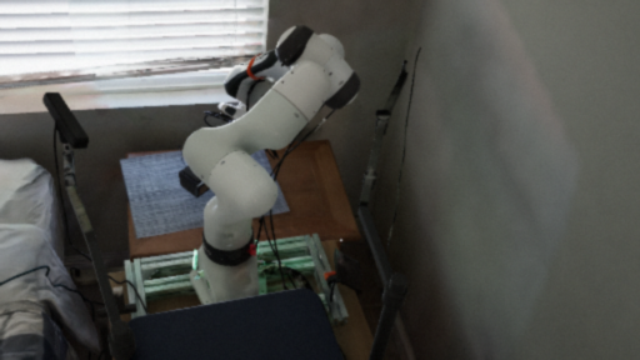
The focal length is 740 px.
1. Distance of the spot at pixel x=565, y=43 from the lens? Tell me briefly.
The depth at the spot at pixel x=565, y=43 is 148 centimeters.
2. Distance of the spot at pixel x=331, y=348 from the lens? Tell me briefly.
The depth at the spot at pixel x=331, y=348 is 142 centimeters.
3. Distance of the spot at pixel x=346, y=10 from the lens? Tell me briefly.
The depth at the spot at pixel x=346, y=10 is 218 centimeters.
